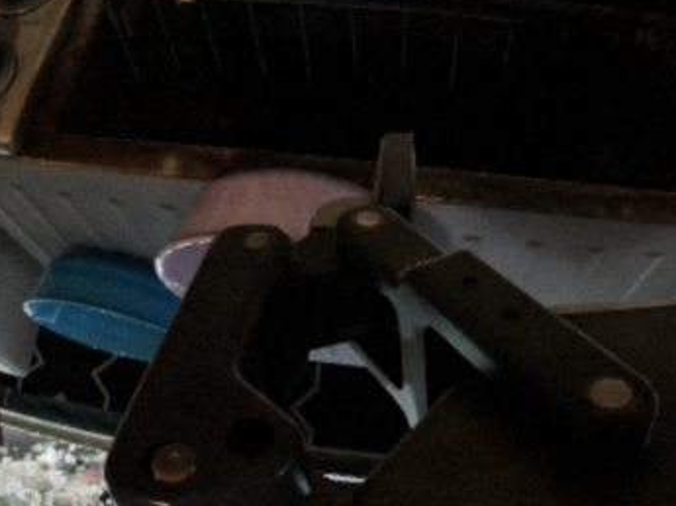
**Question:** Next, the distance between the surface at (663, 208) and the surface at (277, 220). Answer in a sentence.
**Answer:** From the surface at (663, 208) to the surface at (277, 220) it is 6.4in.

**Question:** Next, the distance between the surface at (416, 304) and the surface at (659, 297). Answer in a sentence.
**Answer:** From the surface at (416, 304) to the surface at (659, 297) it is 11.8in.

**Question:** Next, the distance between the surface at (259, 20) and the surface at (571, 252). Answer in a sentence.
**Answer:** From the surface at (259, 20) to the surface at (571, 252) it is 11.1in.

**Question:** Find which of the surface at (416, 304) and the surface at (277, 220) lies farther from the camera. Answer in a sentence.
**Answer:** For the surface at (416, 304) versus the surface at (277, 220), the deeper object is the surface at (277, 220).

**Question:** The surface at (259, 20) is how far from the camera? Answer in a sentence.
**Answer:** Along the camera's viewing axis, the surface at (259, 20) is 18.5in out.

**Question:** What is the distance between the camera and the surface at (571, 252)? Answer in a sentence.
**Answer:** From where the picture was taken, the surface at (571, 252) is about 12.2in away.

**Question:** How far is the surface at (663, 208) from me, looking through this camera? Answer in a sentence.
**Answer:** Relative to the camera, the surface at (663, 208) sits at a depth of 10.8in.

